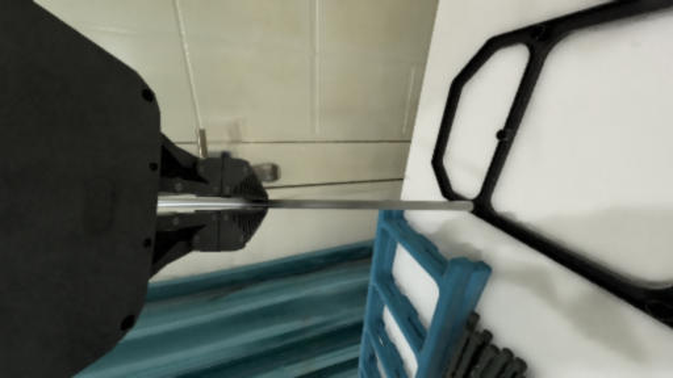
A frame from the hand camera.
**What forward distance along the gripper's pointing direction separates the fingertips from the dark grey rod near x=502, y=364?**
3.9 cm.

**Please give the horizontal and the vertical move that line up the jaws with the dark grey rod near x=502, y=364.**
25.6 cm to the right, 17.0 cm down.

